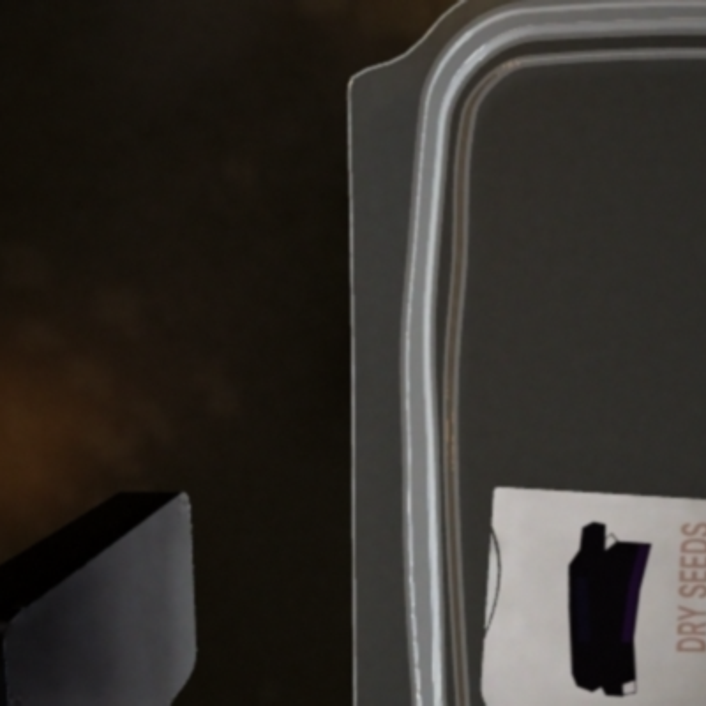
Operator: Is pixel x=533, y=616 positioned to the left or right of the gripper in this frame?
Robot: right
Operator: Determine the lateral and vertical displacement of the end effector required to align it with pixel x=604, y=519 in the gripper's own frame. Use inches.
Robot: right by 1.1in; down by 0.6in
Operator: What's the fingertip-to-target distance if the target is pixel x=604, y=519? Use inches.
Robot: 3.0in
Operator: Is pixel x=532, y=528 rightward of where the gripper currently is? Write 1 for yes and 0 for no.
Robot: 1
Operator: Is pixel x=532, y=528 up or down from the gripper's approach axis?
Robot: down
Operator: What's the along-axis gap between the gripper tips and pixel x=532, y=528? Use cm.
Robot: 6.7cm
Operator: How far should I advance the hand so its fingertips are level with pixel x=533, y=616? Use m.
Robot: 0.067m
